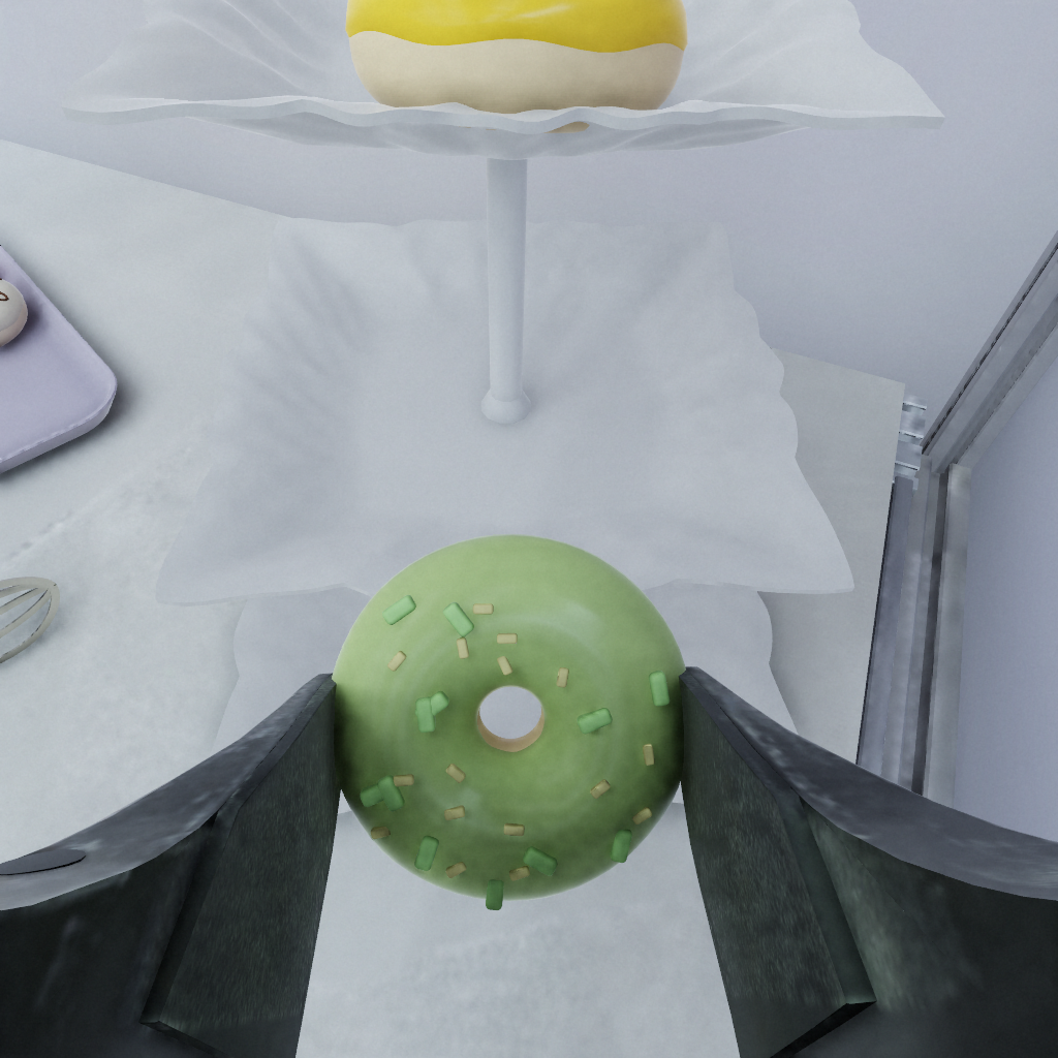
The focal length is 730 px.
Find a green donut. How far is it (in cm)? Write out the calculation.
Pixel: (527, 616)
Opposite edges: (508, 534), (508, 900)
Span in the image = 900 - 534 = 366 px
Actual span ≈ 6.6 cm
Distance = focal length · actual span / span in the image = 730 · 6.6 / 366 = 13.2 cm
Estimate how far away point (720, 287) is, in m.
0.296
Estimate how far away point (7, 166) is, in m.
0.627
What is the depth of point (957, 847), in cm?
6.4
